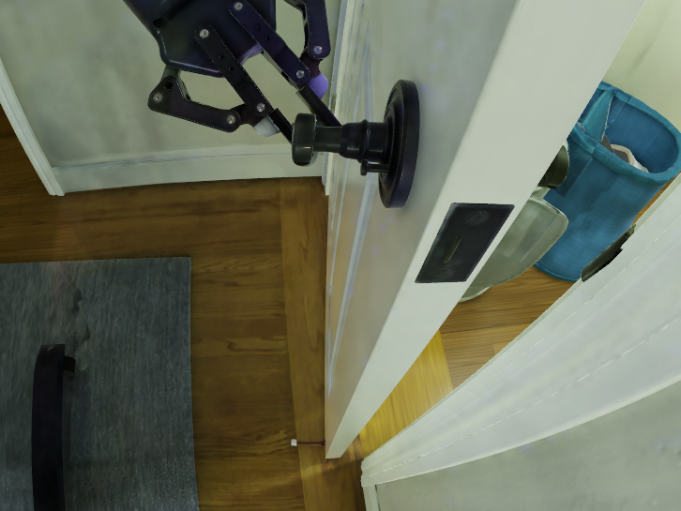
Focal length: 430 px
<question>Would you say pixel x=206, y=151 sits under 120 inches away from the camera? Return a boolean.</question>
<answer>True</answer>
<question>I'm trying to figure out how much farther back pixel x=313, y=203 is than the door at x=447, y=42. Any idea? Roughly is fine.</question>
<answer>48 inches.</answer>
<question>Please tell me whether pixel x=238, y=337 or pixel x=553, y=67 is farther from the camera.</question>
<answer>Pixel x=238, y=337.</answer>
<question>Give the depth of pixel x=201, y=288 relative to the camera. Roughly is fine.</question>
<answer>45 inches.</answer>
